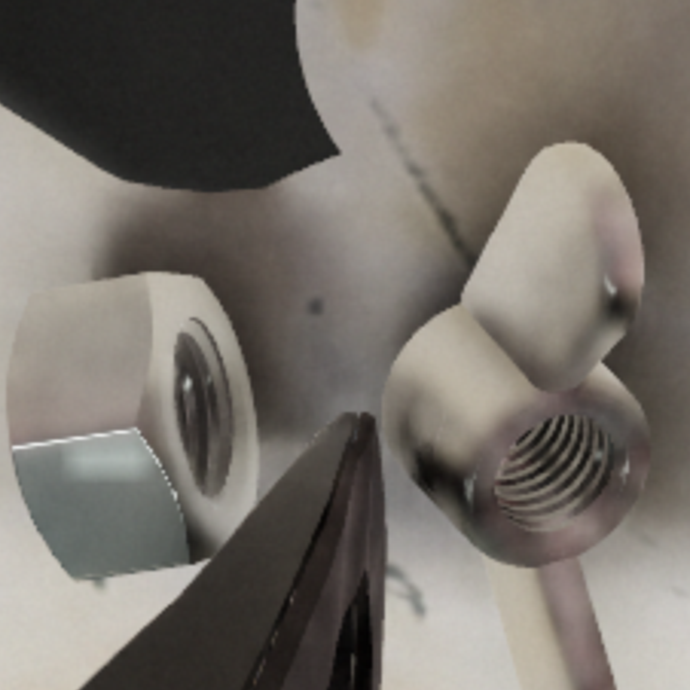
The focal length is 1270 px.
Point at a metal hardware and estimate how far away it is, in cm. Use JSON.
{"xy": [541, 322], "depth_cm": 9.4}
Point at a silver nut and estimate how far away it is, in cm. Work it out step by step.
Pixel: (145, 432)
Edges: (107, 281), (155, 570)
Apparent size = sqrt((155 - 107)**2 + (570 - 281)**2) = 293 px
Real size ~ 2.3 cm
Depth = focal length * real size / apparent size = 1270 * 2.3 / 293 = 10.0 cm
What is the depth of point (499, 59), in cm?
10.5
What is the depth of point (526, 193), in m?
0.09
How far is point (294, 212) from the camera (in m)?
0.11
